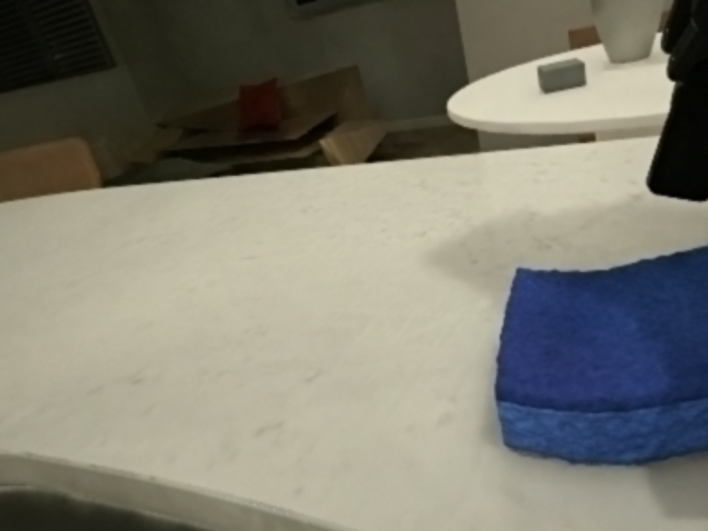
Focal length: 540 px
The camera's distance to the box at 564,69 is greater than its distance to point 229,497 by 117 cm.
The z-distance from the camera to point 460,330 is 21 cm.
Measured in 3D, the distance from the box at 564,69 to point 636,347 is 140 cm.
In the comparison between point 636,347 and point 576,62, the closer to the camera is point 636,347.
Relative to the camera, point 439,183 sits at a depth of 39 cm.
